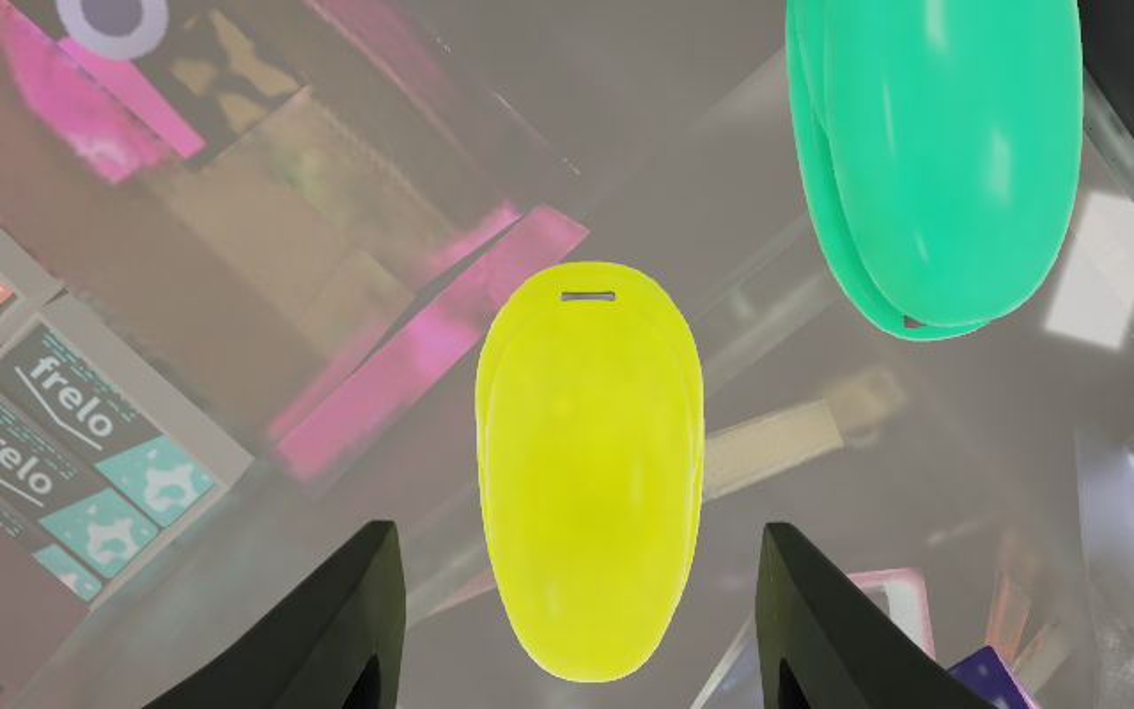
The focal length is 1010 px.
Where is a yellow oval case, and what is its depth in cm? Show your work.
Position in the image: (594, 350)
Edges: (589, 262), (589, 682)
Span in the image = 682 - 262 = 420 px
Actual span ≈ 5.4 cm
Distance from the camera = focal length · actual span / span in the image = 1010 · 5.4 / 420 = 13.0 cm
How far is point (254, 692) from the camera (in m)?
0.076
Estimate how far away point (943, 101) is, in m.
0.105
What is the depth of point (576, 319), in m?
0.122
